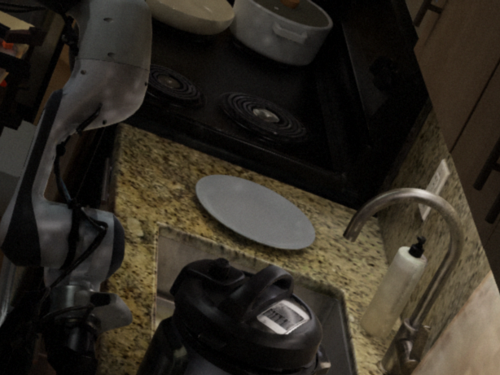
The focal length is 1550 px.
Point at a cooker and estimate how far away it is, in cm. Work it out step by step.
Pixel: (256, 329)
Edge pixels: (169, 290), (322, 329)
Size in pixels = sqrt((322 - 169)^2 + (329 - 290)^2) = 158 px
Physical size ≈ 23.8 cm
Distance = focal length * physical size / size in pixels = 1550 * 23.8 / 158 = 233.5 cm
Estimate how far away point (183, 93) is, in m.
3.383
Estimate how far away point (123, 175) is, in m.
3.080
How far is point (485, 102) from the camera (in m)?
2.114
